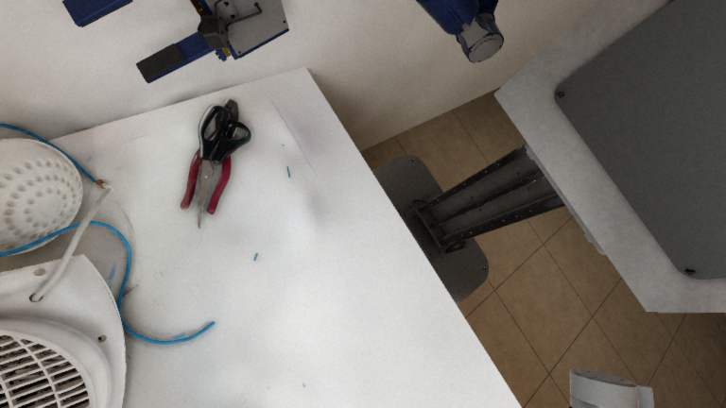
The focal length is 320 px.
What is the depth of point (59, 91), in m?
0.397
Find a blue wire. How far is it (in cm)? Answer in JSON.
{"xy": [129, 262], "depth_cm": 42.8}
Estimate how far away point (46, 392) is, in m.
0.289
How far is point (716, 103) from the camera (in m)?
0.220
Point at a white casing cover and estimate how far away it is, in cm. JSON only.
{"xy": [80, 307], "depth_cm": 33.3}
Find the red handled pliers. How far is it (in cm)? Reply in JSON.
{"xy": [188, 200], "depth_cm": 47.2}
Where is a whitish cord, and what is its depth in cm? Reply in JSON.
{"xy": [77, 233], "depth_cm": 31.6}
